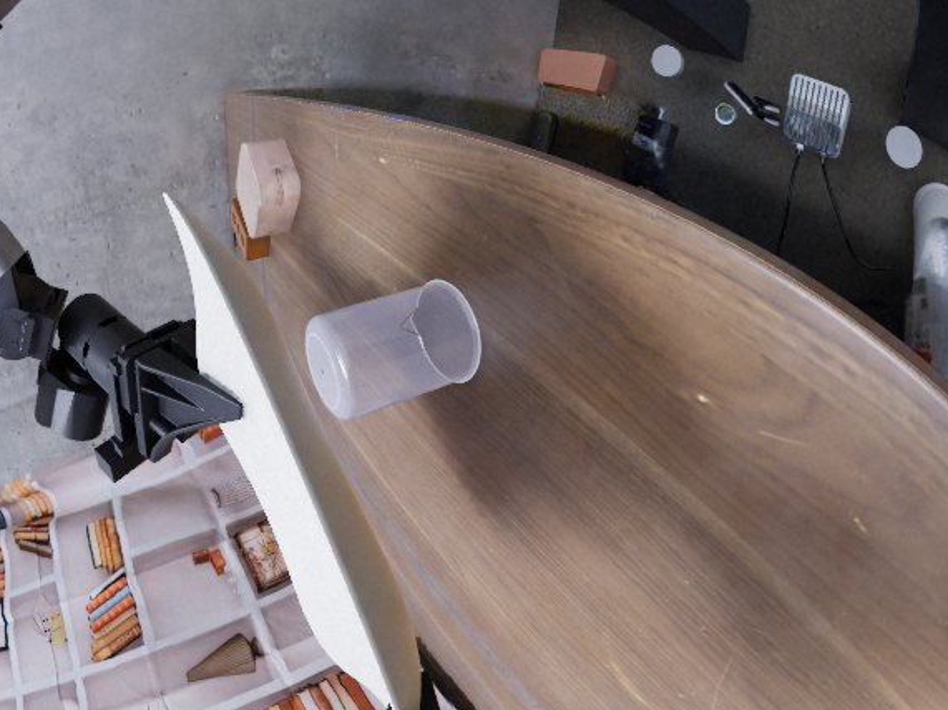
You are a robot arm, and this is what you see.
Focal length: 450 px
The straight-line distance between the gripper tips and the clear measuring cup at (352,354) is 175 millimeters.
